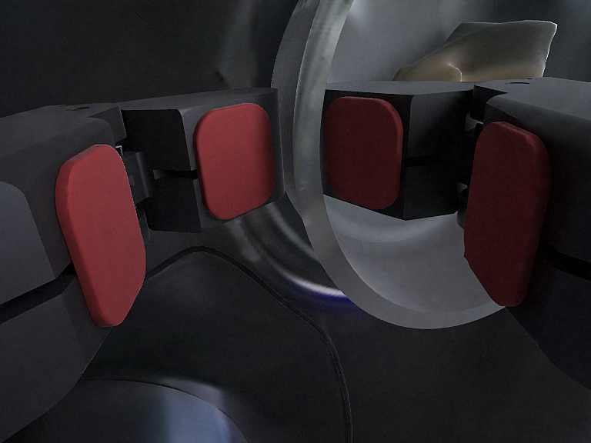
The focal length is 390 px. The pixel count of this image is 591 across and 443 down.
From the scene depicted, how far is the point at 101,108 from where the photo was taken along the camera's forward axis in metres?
0.105

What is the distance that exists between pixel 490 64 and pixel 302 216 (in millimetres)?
118

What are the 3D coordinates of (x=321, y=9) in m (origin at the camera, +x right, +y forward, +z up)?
(0.007, 0.111, 0.060)

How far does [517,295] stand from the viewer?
7.2 centimetres

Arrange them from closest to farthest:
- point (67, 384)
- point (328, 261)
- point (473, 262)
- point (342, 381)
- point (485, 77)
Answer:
point (67, 384), point (473, 262), point (328, 261), point (485, 77), point (342, 381)

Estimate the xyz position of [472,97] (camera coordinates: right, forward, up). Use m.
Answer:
(0.049, 0.108, 0.034)

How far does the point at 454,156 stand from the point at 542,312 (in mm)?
61

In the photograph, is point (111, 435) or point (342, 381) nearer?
point (111, 435)

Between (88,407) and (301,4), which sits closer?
(301,4)

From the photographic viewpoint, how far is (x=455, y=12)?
0.200 meters

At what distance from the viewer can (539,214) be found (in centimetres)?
6.5

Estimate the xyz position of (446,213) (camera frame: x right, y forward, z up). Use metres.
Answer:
(0.048, 0.124, 0.003)

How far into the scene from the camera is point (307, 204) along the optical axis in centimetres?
13.2

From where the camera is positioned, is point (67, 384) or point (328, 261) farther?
point (328, 261)

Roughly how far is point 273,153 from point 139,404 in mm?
153

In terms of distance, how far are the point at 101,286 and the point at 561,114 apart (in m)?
0.086

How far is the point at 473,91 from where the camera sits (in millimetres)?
107

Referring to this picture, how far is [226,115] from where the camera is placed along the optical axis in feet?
0.378

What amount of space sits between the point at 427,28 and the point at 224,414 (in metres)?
0.250

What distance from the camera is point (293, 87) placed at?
0.459ft

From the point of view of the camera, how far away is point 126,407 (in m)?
0.196

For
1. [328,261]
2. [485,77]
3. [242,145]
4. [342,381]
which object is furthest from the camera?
[342,381]

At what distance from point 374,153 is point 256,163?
3.8 centimetres
